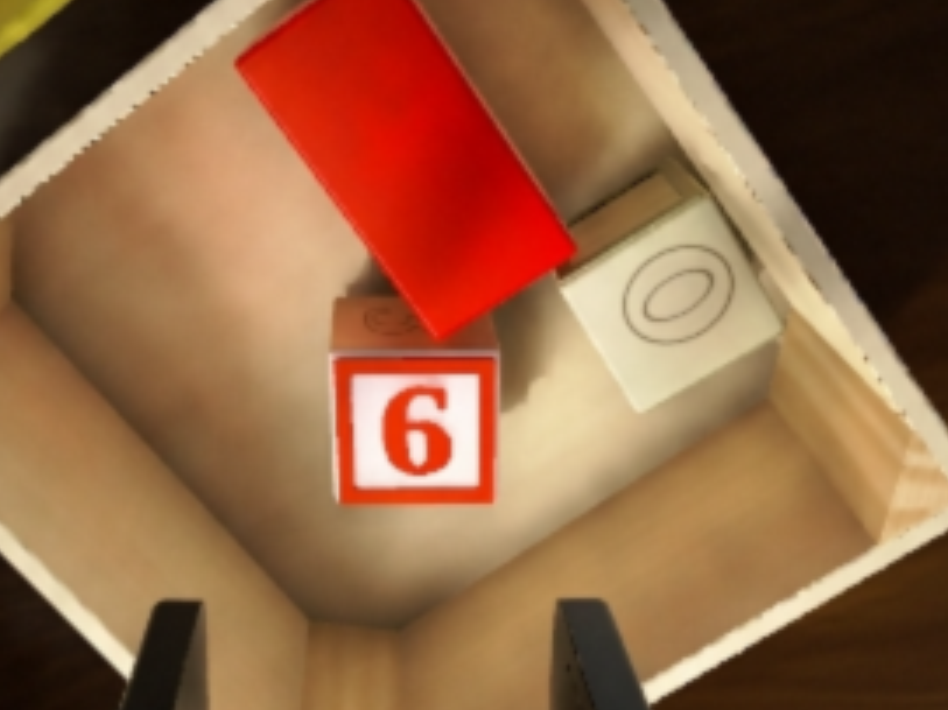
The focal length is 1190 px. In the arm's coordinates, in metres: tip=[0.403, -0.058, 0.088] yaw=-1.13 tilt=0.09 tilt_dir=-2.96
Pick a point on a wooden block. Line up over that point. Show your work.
Wooden block: pixel (624, 274)
Where the gripper would land: (383, 450)
Gap right in the picture ≈ 0.041 m
Gap up in the picture ≈ 0.034 m
Picture right, in the arm's axes = (cos(yaw), sin(yaw)) = (cos(-1.13), sin(-1.13)) = (0.427, -0.904)
Picture up, in the arm's axes = (-sin(yaw), cos(yaw)) = (0.904, 0.427)
Move = gap right * picture right + gap up * picture up = 0.041 * (0.427, -0.904) + 0.034 * (0.904, 0.427) = (0.048, -0.023) m
Target = tip + move = (0.403, -0.058) + (0.048, -0.023) = (0.451, -0.081) m
Length of the move = sqrt(0.048^2 + (-0.023)^2) = 0.053 m
Lined up to begin with (within 0.02 m)? 0.053 >= 0.02, so no
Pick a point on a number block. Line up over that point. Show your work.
Number block: pixel (379, 365)
Where the gripper would land: (383, 450)
Gap right in the picture ≈ -0.001 m
Gap up in the picture ≈ 0.017 m
Picture right, in the arm's axes = (cos(yaw), sin(yaw)) = (cos(-1.13), sin(-1.13)) = (0.427, -0.904)
Picture up, in the arm's axes = (-sin(yaw), cos(yaw)) = (0.904, 0.427)
Move = gap right * picture right + gap up * picture up = -0.001 * (0.427, -0.904) + 0.017 * (0.904, 0.427) = (0.015, 0.008) m
Target = tip + move = (0.403, -0.058) + (0.015, 0.008) = (0.418, -0.050) m
Length of the move = sqrt(0.015^2 + 0.008^2) = 0.017 m
Lined up to begin with (within 0.02 m)? 0.017 < 0.02, so yes
